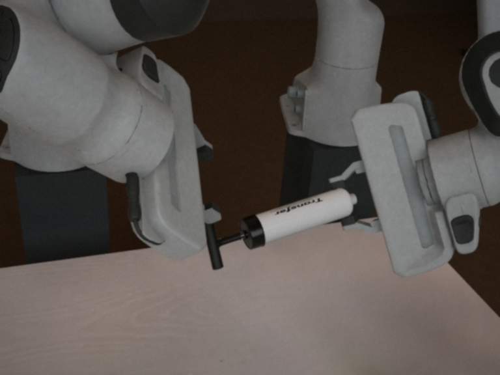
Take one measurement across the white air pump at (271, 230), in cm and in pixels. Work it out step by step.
Real size: about 17.8 cm
Opposite edges: (207, 246), (352, 210)
Size in pixels = sqrt((352 - 207)^2 + (246 - 210)^2) = 149 px
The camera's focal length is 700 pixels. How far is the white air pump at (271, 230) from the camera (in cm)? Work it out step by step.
Distance from the camera = focal length * real size / size in pixels = 700 * 17.8 / 149 = 83.6 cm
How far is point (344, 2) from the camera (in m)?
1.124
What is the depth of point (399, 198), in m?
0.798
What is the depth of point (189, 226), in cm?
65.0
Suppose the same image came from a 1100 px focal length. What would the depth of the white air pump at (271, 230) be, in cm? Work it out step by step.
Distance from the camera = focal length * real size / size in pixels = 1100 * 17.8 / 149 = 131.4 cm
